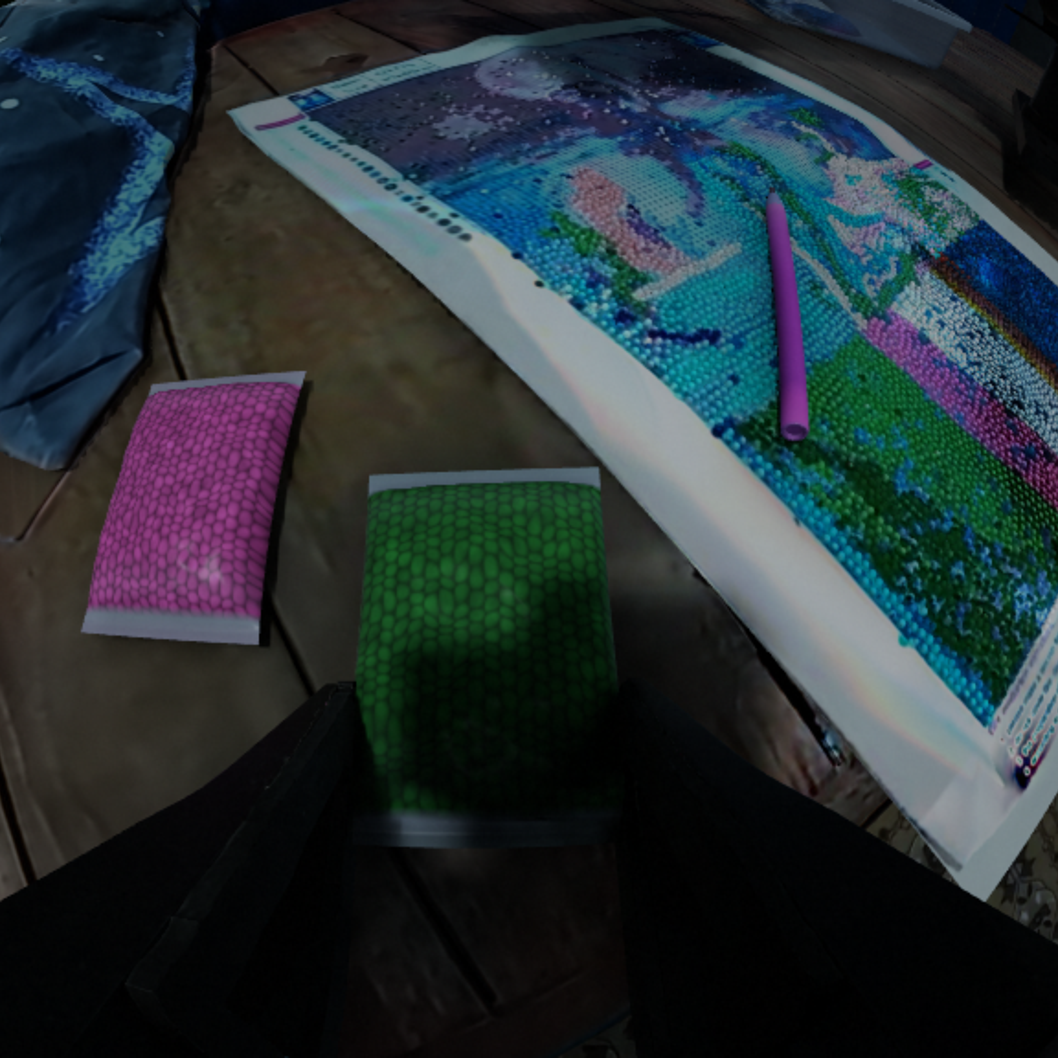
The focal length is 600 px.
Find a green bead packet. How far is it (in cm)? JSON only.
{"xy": [460, 555], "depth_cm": 9.8}
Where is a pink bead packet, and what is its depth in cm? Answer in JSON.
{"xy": [202, 522], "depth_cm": 11.6}
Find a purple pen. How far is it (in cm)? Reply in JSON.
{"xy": [792, 386], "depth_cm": 13.3}
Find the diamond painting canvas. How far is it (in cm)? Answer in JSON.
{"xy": [1005, 439], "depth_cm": 13.4}
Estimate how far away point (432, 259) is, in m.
0.163
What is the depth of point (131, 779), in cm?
10.5
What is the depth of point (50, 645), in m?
0.118
